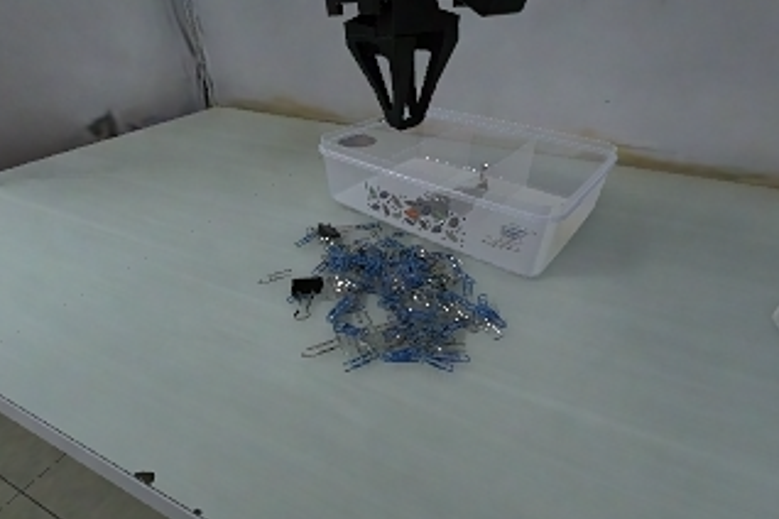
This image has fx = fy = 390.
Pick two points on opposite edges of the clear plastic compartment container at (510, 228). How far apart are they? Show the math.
True size ≈ 28.0 cm
Edge pixels: (323, 158), (587, 213)
Size in the image = √((587 - 323)² + (213 - 158)²) = 270 px
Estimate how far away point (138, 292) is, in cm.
33.4
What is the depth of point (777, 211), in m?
0.47
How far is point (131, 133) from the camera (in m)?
0.68
